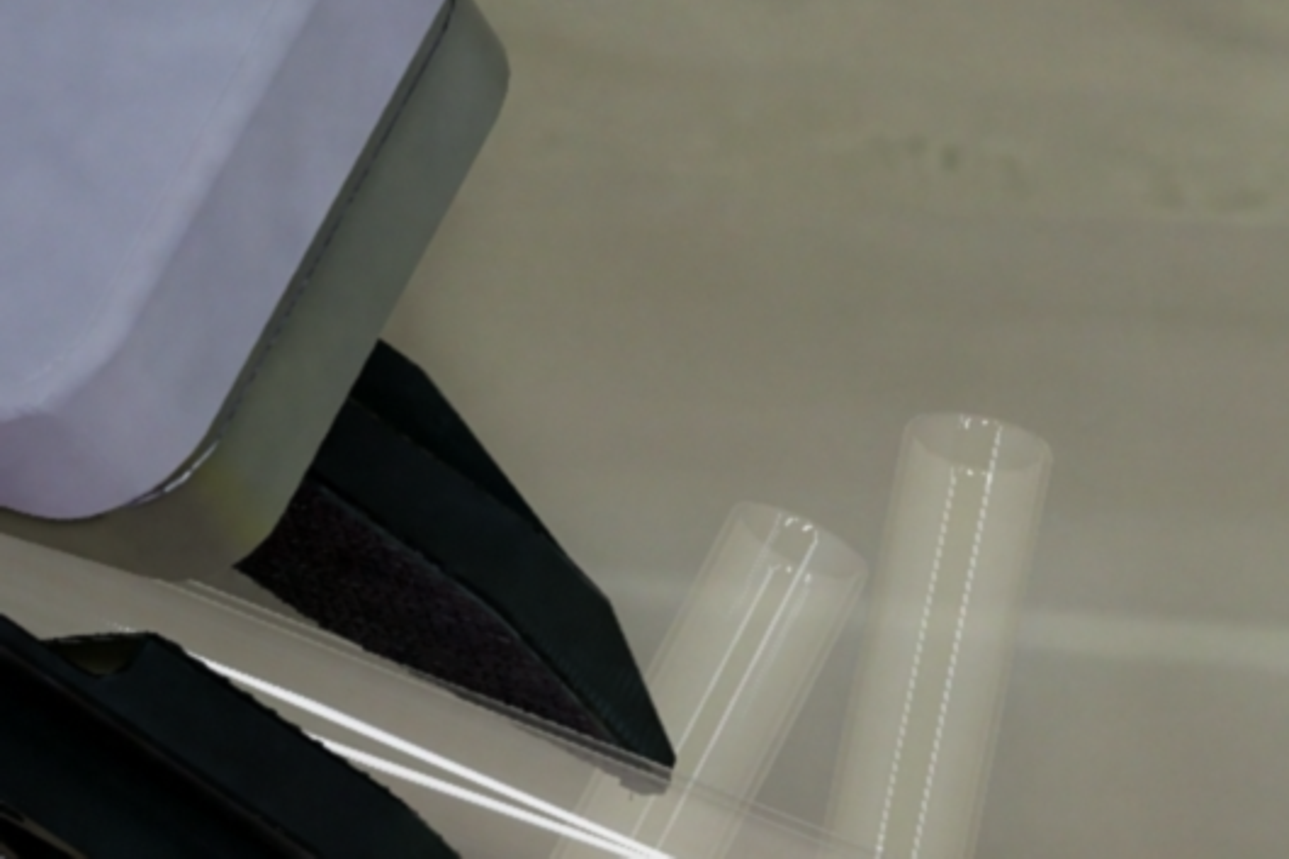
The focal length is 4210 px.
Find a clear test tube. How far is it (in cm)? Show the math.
Position in the image: (976, 466)
Edges: (865, 621), (1013, 651)
Span in the image = √((1013 - 865)² + (651 - 621)²) = 151 px
Physical span ≈ 1.5 cm
Distance = focal length · physical span / span in the image = 4210 · 1.5 / 151 = 41.8 cm
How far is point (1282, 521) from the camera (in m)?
0.424
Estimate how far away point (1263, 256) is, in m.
0.435
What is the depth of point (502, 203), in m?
0.434
